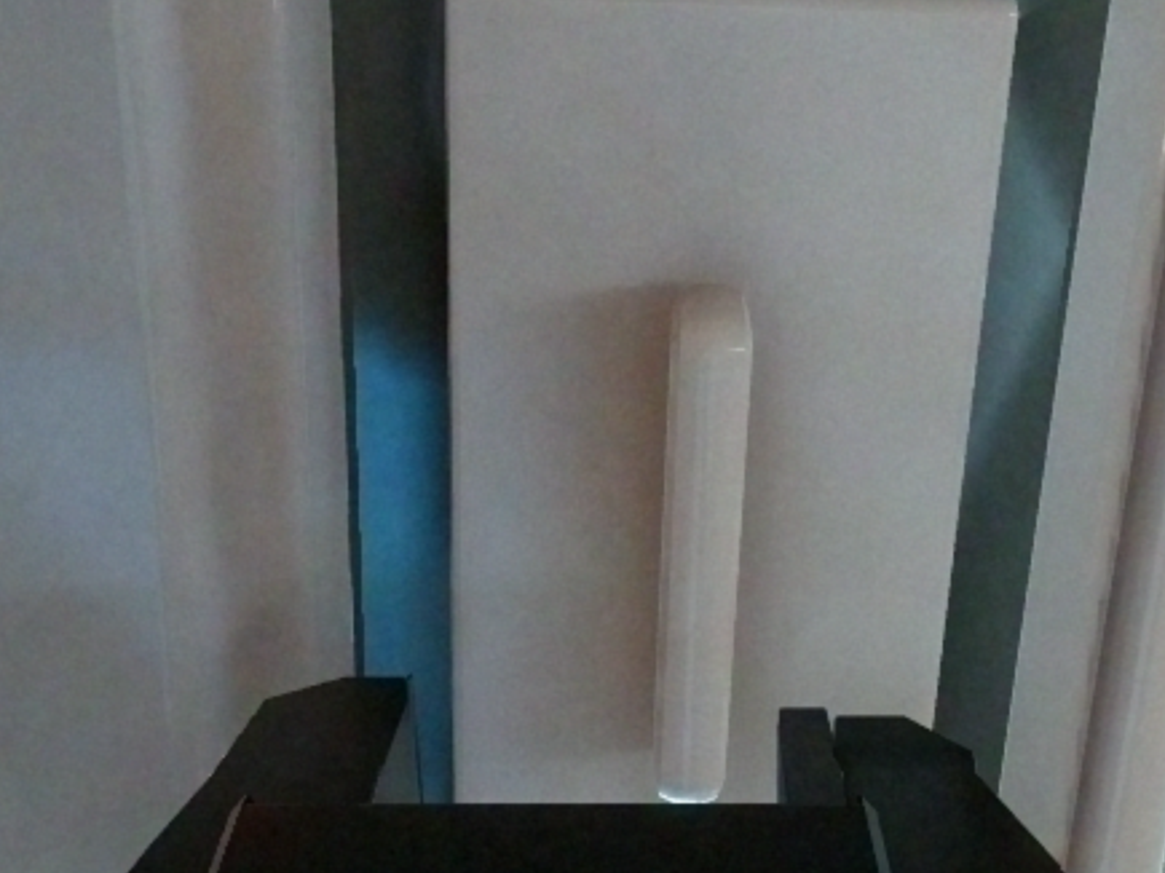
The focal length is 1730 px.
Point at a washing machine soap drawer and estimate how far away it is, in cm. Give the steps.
Location: (641, 378)
Endpoints: (449, 386), (974, 386)
Apparent size = 974 − 449 = 525 px
Physical size ≈ 5.0 cm
Depth = focal length × physical size / apparent size = 1730 × 5.0 / 525 = 16.5 cm
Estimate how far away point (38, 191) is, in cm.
14.7
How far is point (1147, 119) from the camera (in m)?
0.160
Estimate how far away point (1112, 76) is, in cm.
15.8
